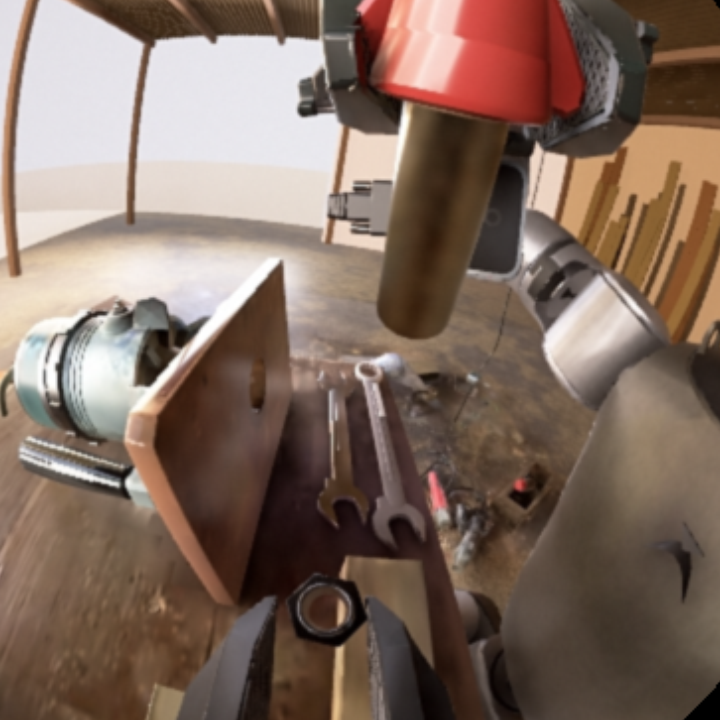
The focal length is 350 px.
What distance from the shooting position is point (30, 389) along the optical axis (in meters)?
0.21

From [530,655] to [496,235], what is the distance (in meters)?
0.28

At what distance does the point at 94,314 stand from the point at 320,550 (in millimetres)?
279

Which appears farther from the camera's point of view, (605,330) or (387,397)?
(387,397)

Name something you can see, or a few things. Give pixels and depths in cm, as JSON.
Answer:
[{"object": "dark hex fitting", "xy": [358, 613], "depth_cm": 8.6}, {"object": "open end wrench", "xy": [340, 455], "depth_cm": 34.3}, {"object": "combination wrench", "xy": [399, 506], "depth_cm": 30.0}]

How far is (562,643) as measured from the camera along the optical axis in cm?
14.1

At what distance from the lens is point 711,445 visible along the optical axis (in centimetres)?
9.3

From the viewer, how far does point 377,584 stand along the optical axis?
8.13 inches

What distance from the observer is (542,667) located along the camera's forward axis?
15.7 centimetres

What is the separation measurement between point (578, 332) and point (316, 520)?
244mm

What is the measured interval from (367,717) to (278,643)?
8.0 centimetres

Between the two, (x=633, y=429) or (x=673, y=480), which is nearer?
(x=673, y=480)

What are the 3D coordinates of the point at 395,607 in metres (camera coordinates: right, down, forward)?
(0.026, 0.161, 0.192)

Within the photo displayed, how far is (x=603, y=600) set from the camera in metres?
0.12

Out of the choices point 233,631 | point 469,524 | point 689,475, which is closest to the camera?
point 233,631

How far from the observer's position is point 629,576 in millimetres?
108

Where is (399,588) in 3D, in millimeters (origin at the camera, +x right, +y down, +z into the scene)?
(30, 154, 206)

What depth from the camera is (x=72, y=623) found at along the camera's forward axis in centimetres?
13.4
